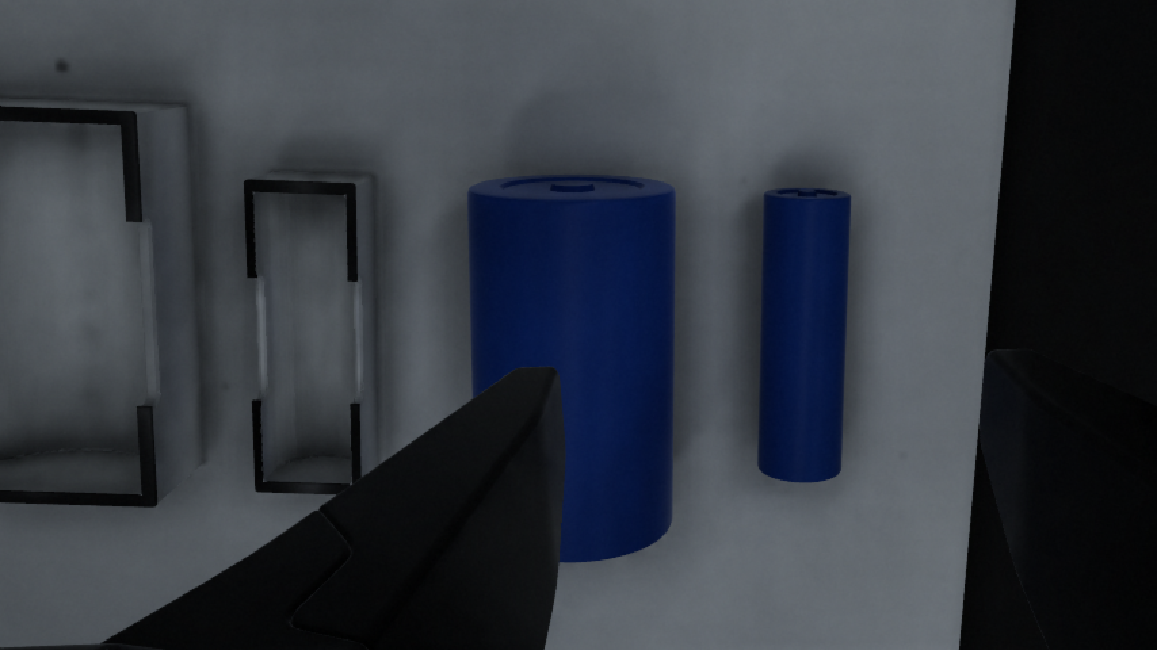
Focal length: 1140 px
what length is the thin blue cylinder at 816,337
Use a full sentence. At full length, the thin blue cylinder at 816,337 measures close to 0.050 meters.
What width must the gripper clear to close on the thin blue cylinder at 816,337? Use a full sentence. The thin blue cylinder at 816,337 is approximately 0.015 meters in width.
